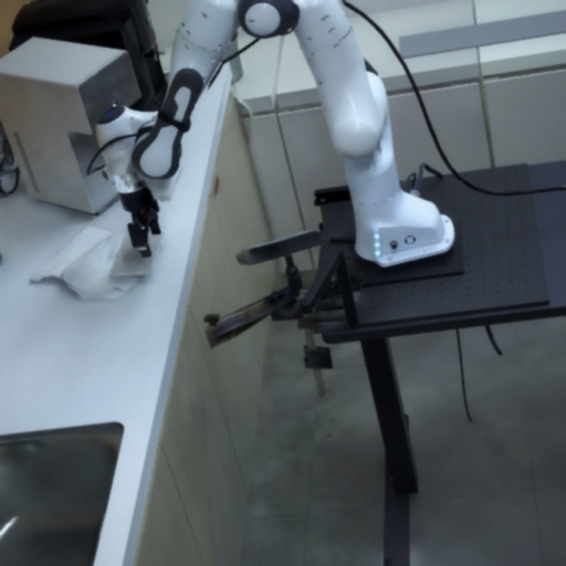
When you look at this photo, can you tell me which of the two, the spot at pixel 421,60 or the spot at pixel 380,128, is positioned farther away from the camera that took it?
The spot at pixel 421,60.

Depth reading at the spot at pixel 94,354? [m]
2.95 m.

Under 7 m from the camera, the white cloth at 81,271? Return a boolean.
True

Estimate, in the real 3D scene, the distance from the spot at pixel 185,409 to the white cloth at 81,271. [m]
0.42 m.

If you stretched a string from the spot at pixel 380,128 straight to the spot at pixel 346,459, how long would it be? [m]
1.22 m.

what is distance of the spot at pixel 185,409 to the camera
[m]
3.03 m.

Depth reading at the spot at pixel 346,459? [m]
3.79 m.

